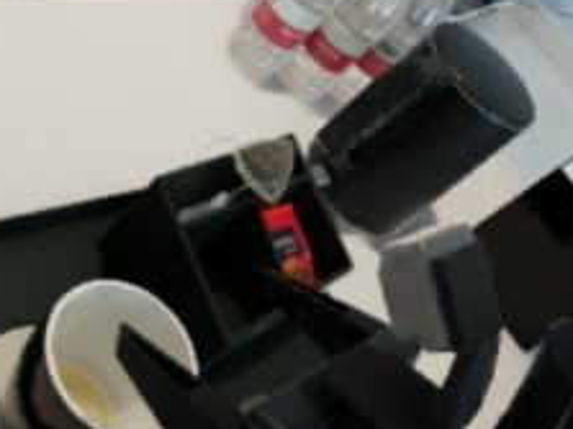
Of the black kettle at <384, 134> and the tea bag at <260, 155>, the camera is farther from the black kettle.
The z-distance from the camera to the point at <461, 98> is 678 millimetres.
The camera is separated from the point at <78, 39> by 683 millimetres.
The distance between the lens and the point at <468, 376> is 310 millimetres.
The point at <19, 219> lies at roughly 516 millimetres from the camera.
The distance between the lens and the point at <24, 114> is 595 millimetres.
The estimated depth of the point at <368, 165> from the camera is 740 millimetres.
